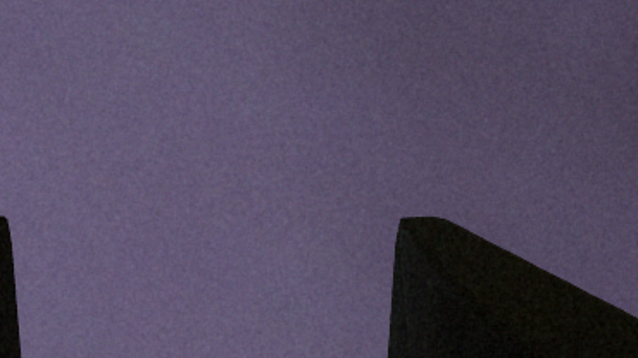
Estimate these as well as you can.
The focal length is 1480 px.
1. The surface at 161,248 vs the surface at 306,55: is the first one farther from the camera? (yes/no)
Yes
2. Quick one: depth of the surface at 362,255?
Its depth is about 6.1 inches.
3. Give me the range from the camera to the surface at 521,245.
5.7 inches from the camera.
